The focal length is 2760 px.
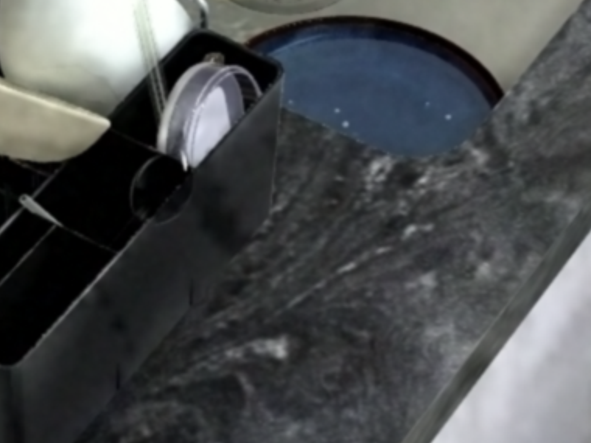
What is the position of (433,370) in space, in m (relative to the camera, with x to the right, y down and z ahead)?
(0.078, 0.085, 1.561)

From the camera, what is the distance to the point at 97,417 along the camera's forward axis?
153.1 centimetres

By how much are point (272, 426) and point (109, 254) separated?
18.0 cm

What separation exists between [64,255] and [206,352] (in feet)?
0.545

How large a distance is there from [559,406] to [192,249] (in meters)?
0.431

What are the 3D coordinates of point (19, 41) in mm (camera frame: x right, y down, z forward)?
(-151, -99, 1516)

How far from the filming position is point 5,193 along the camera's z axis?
5.031 feet

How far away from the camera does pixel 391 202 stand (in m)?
1.651

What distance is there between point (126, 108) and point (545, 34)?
56.9cm

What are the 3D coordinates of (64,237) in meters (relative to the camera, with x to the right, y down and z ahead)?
(-0.118, 0.008, 1.415)

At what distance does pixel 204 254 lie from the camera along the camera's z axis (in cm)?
150.7

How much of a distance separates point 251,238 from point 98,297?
242 millimetres

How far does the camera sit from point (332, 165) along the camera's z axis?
1.671m

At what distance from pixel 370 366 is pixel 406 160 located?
0.545ft

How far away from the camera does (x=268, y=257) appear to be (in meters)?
1.617

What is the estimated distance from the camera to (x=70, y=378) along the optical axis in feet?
4.637

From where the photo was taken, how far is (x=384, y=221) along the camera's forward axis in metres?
1.640

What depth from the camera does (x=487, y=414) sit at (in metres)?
1.681
